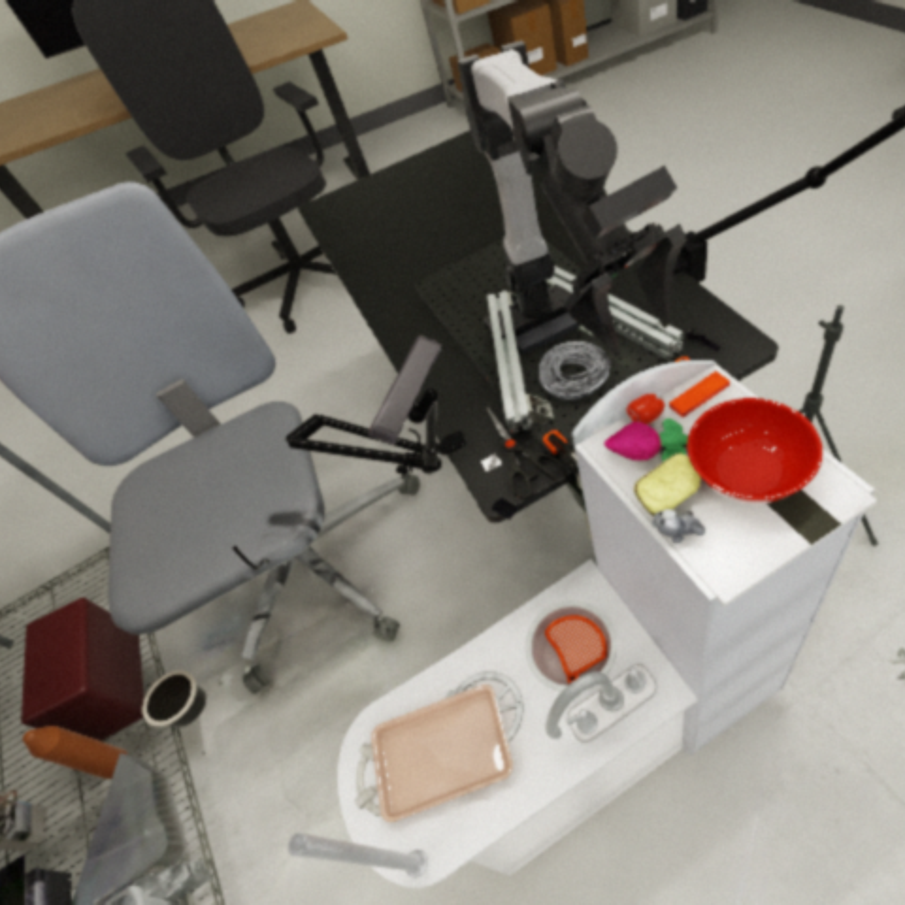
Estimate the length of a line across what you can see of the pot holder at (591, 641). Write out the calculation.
Actual span ≈ 10.0 cm
Opposite edges: (565, 616), (590, 667)
Span in the image = √((590 - 565)² + (667 - 616)²) = 57 px
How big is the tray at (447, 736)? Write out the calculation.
Actual span ≈ 21.6 cm
Opposite edges: (377, 776), (504, 727)
Span in the image = √((504 - 377)² + (776 - 727)²) = 136 px
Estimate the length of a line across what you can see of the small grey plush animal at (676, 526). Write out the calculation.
Actual span ≈ 6.5 cm
Opposite edges: (650, 524), (704, 529)
Span in the image = √((704 - 650)² + (529 - 524)²) = 54 px
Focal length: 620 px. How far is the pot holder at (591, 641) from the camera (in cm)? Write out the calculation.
Depth = focal length × actual span / span in the image = 620 × 10.0 / 57 = 108.8 cm
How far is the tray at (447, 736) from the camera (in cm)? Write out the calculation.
Depth = focal length × actual span / span in the image = 620 × 21.6 / 136 = 98.5 cm
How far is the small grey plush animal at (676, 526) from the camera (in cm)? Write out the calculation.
Depth = focal length × actual span / span in the image = 620 × 6.5 / 54 = 74.6 cm
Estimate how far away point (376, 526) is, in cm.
186.5
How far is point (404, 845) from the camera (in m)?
0.935
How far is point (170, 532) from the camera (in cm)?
136.5
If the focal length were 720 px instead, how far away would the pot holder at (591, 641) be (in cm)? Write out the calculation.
Depth = focal length × actual span / span in the image = 720 × 10.0 / 57 = 126.3 cm
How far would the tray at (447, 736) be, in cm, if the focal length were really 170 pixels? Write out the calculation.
Depth = focal length × actual span / span in the image = 170 × 21.6 / 136 = 27.0 cm
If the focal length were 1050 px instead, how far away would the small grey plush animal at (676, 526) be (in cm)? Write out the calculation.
Depth = focal length × actual span / span in the image = 1050 × 6.5 / 54 = 126.4 cm
